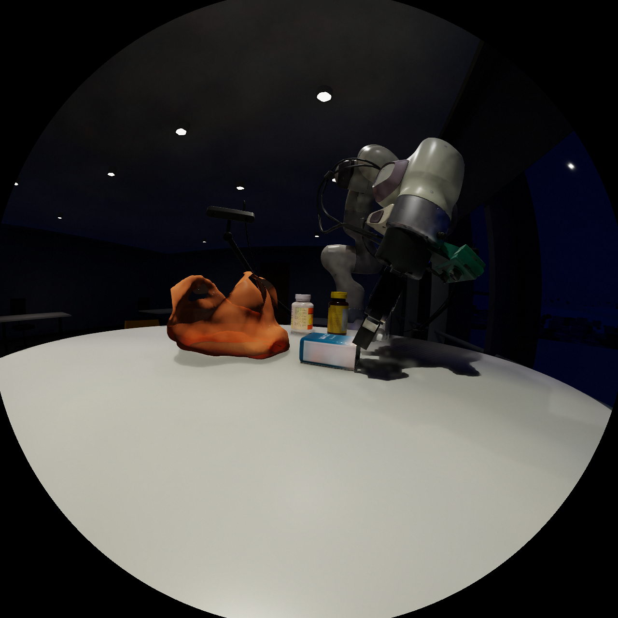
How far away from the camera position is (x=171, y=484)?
0.076m

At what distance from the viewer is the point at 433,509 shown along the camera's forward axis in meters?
0.067

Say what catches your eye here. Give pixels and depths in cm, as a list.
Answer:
- orange bag [206,316]: 42.2 cm
- yellow bottle [334,324]: 52.3 cm
- white bottle [304,314]: 53.6 cm

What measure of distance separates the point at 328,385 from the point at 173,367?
0.662 feet

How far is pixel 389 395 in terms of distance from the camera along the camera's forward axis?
21.3 centimetres

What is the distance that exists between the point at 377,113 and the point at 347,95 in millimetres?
286

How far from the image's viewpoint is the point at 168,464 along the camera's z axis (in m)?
0.091

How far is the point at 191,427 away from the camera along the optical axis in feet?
0.444

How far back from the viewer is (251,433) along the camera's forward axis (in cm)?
14.2

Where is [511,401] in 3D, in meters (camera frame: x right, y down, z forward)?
(0.228, 0.104, 0.157)

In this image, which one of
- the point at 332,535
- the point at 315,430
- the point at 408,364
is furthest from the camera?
the point at 408,364

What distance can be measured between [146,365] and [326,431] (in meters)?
0.251

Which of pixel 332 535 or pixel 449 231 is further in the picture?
pixel 449 231

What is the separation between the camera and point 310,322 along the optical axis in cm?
54.6

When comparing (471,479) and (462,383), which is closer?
(471,479)

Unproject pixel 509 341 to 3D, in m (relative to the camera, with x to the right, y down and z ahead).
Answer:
(1.088, 0.177, 0.836)

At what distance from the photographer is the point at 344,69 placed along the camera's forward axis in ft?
2.531

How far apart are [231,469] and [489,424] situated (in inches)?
8.29
